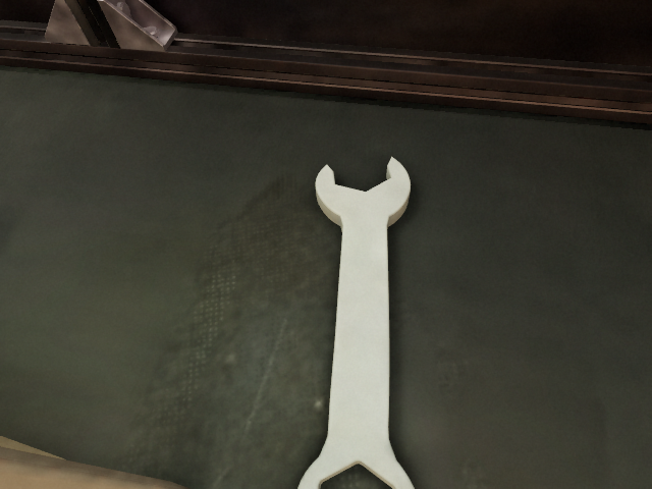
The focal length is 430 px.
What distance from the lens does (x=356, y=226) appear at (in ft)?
0.600

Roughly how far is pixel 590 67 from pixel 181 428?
0.250m

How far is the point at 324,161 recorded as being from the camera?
21.8 centimetres

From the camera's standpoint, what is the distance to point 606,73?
0.215m

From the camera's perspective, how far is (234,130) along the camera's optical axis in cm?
23.3

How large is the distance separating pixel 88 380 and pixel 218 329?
0.169 ft

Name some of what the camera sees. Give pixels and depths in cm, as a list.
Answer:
- wrench [364,274]: 17.0 cm

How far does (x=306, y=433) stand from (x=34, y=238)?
0.156 m

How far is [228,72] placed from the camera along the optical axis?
0.826 feet

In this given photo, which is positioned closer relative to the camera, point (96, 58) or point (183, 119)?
point (183, 119)

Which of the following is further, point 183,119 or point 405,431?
point 183,119

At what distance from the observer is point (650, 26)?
0.200 metres

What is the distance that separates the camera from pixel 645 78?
21.5 cm

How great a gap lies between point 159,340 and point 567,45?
0.242 meters

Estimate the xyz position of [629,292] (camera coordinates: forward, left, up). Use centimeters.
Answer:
(17.1, -12.1, -1.9)

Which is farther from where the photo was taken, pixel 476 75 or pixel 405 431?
pixel 476 75

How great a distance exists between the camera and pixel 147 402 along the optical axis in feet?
0.515

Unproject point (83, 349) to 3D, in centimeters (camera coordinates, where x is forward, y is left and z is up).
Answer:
(16.9, 9.6, -4.2)
